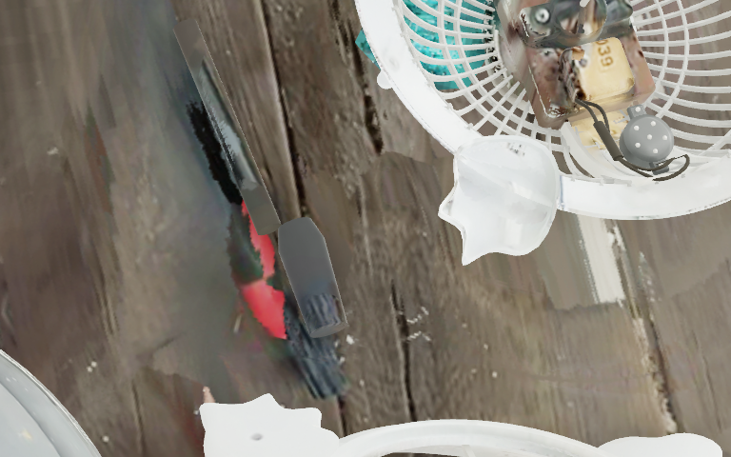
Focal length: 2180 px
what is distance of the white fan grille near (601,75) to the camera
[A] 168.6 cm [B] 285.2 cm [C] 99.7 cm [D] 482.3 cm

C

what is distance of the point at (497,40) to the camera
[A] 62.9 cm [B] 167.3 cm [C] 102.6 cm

C

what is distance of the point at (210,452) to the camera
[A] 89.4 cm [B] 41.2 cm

A

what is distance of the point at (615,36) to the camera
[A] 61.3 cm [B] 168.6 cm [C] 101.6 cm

C

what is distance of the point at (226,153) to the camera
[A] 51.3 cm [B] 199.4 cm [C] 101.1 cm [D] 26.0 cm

C

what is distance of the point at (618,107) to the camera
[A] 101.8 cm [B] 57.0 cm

A

